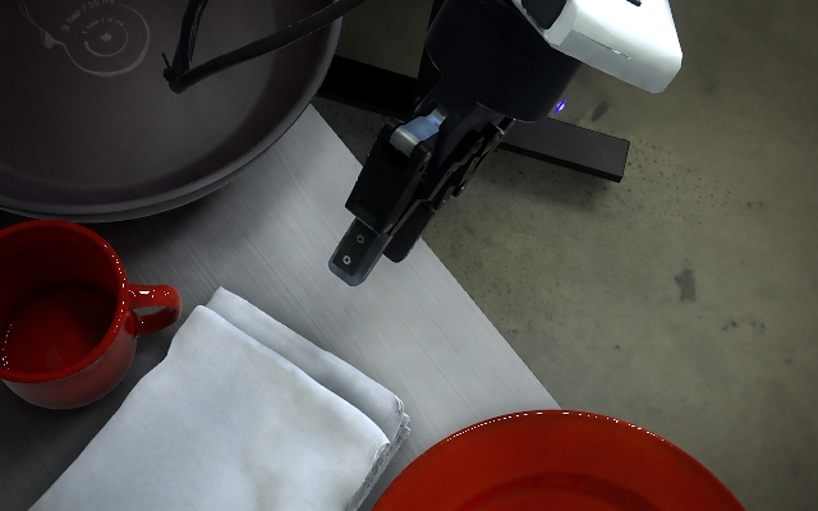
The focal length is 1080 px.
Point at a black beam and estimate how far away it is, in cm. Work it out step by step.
Position in the image: (597, 146)
Edges: (558, 166), (570, 123)
Apparent size = sqrt((570 - 558)^2 + (166 - 123)^2) = 45 px
Physical size ≈ 7.2 cm
Depth = focal length * physical size / apparent size = 1080 * 7.2 / 45 = 172.8 cm
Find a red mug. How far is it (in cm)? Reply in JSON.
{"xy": [74, 344], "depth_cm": 63.9}
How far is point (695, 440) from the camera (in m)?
1.627
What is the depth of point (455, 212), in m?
1.734
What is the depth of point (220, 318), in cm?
63.1
